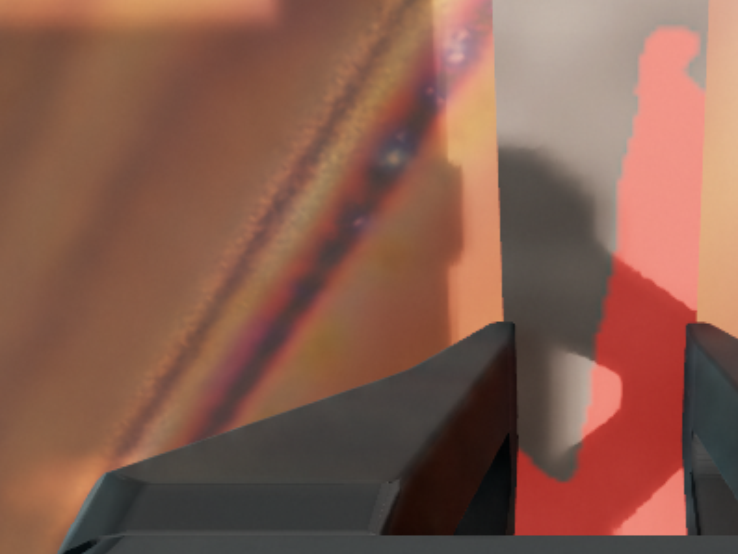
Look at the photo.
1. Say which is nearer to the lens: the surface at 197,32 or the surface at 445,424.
surface at 445,424
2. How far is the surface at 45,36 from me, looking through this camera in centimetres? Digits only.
21.1
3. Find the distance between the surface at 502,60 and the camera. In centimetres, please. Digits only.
14.0
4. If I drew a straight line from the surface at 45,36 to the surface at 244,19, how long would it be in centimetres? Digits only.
2.9
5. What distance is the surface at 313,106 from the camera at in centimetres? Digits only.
20.9
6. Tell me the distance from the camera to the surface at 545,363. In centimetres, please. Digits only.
15.6
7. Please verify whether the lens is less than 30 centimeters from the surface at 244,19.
Yes.
